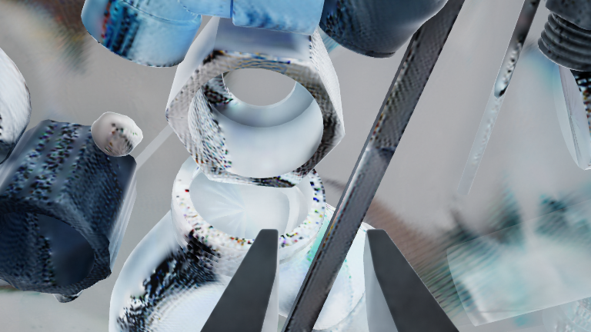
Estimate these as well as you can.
(1) In the actual world, the small white fitting @ [118, 128] is how far from the thin dark metal rod @ [367, 170]? Measure in mm. Spell it out.
Solution: seventy-eight millimetres
(2) Can you tell how far the point at [576, 103] is from the camera? Measure in mm. Spell it out.
Solution: one hundred sixty-five millimetres
(3) which is nearer, the point at [186, 77] or the white hexagonal nut @ [295, 141]
Solution: the point at [186, 77]
(4) Estimate how far from the lens the small white fitting @ [118, 128] is. Measure in mm. Spell it out.
Solution: one hundred eighty-one millimetres
